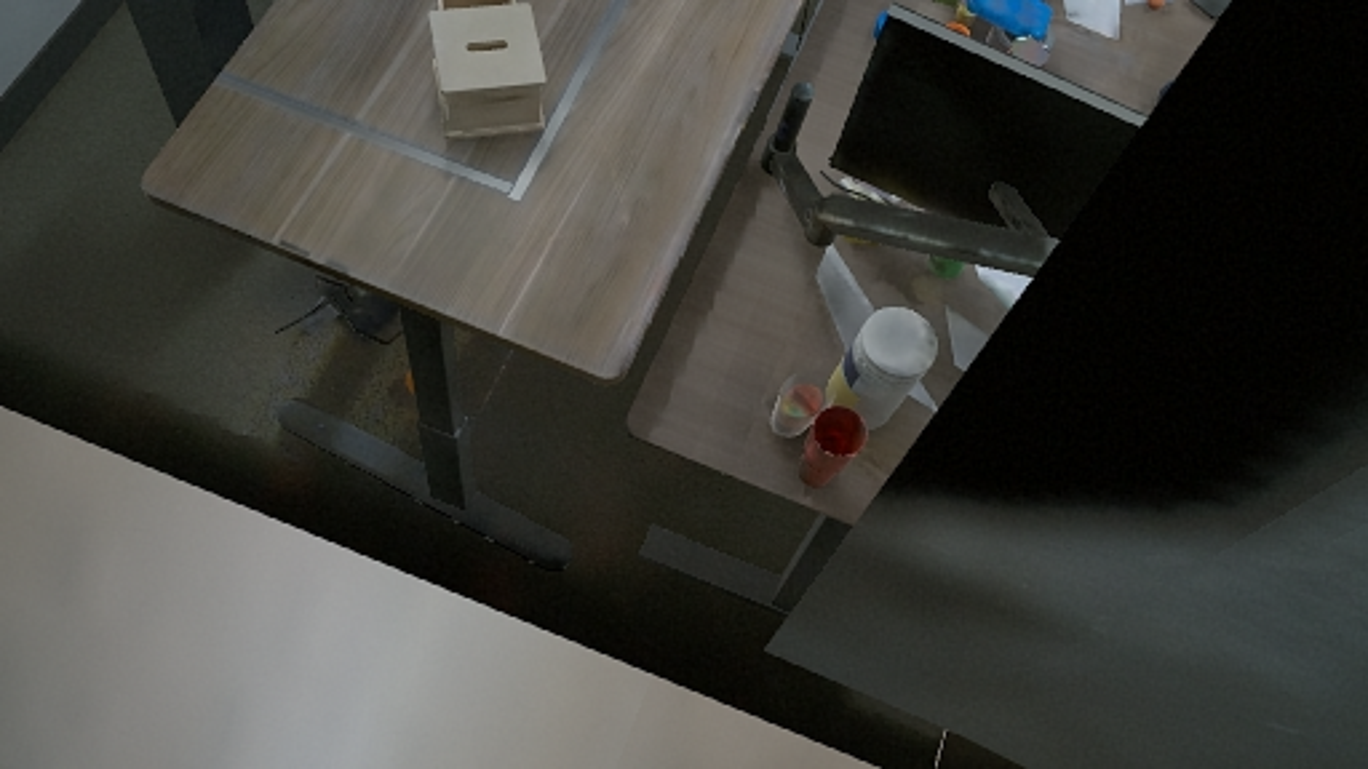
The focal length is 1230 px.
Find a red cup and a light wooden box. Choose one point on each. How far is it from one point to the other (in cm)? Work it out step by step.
Red cup: at (826, 436), depth ~ 174.5 cm
Light wooden box: at (500, 44), depth ~ 178.1 cm
Gap in the image plane ~ 73.5 cm
Depth gap = 178.1 - 174.5 = 3.6 cm
Distance = sqrt(gap in the image plane**2 + depth gap**2) = sqrt(73.5**2 + 3.6**2) = 73.6 cm
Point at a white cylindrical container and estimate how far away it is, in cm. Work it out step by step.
Pixel: (867, 391)
Edge pixels: (852, 343), (914, 386)
Size in the image = sqrt((914 - 852)**2 + (386 - 343)**2) = 75 px
Real size ~ 10.2 cm
Depth = focal length * real size / size in the image = 1230 * 10.2 / 75 = 167.3 cm
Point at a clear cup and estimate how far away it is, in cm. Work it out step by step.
Pixel: (781, 420)
Edge pixels: (772, 428), (826, 374)
Size in the image = sqrt((826 - 772)**2 + (428 - 374)**2) = 76 px
Real size ~ 11.2 cm
Depth = focal length * real size / size in the image = 1230 * 11.2 / 76 = 181.3 cm
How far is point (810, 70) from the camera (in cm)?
211.3
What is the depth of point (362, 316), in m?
2.653
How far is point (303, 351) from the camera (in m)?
2.623
